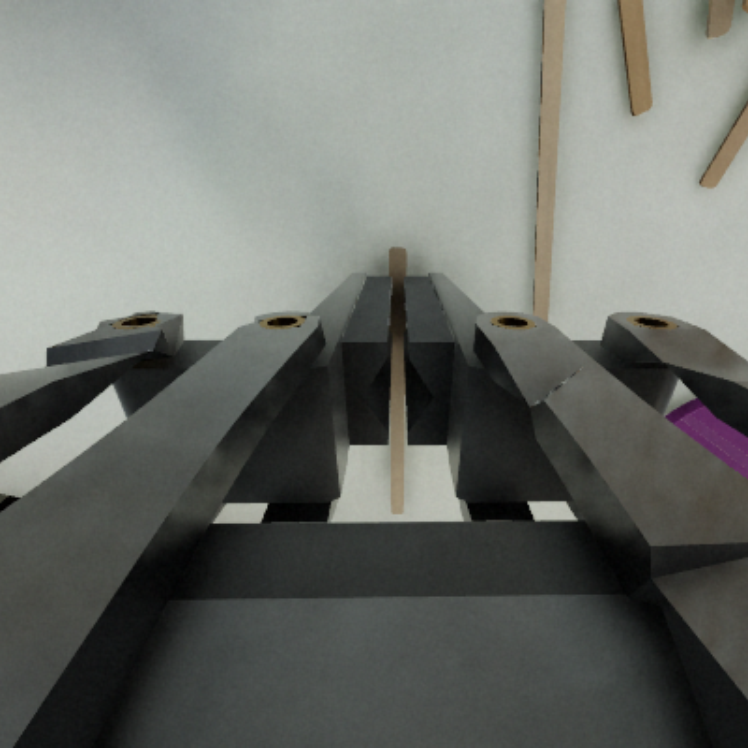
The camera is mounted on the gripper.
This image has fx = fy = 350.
### to point at the wooden stick at pixel column 634, row 36 how must the gripper move in left right and up down
(in centimeters)
Just 6.3 centimeters to the right and 7.0 centimeters up.

### find the forward offset of the wooden stick at pixel column 634, row 36 from the fingertips along the gripper's axis
(in centimeters)
Around 1.4 centimeters forward.

